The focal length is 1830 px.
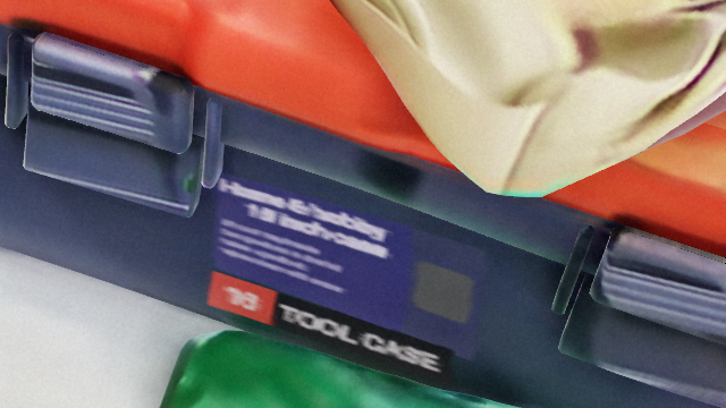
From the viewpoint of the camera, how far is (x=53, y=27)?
0.650 meters

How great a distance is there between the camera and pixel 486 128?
574mm

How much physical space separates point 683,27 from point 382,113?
11.0cm

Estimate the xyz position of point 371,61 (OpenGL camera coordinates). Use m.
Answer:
(0.003, 0.048, -0.621)

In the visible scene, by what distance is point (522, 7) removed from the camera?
563mm

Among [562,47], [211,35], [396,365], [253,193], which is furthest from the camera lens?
[396,365]

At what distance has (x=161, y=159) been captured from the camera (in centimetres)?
67.5

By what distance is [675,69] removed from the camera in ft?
1.845

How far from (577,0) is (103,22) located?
0.176 metres

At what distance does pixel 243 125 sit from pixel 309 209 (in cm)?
4.9

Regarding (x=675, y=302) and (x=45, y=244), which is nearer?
(x=675, y=302)

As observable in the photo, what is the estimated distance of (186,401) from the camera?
71.1 cm

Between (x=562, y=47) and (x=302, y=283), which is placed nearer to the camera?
(x=562, y=47)

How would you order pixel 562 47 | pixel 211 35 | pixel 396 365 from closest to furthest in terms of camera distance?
pixel 562 47 < pixel 211 35 < pixel 396 365

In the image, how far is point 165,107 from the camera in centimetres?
64.6

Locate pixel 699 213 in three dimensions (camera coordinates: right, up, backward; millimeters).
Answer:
(114, -3, -623)

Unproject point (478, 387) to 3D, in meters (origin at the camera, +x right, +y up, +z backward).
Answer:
(0.046, -0.073, -0.729)

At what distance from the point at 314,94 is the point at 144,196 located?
3.75 inches

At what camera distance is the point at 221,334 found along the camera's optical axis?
743 millimetres

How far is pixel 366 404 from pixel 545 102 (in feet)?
0.624

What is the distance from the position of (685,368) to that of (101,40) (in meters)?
0.241

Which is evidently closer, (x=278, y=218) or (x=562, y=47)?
(x=562, y=47)

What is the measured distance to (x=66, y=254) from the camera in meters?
0.747
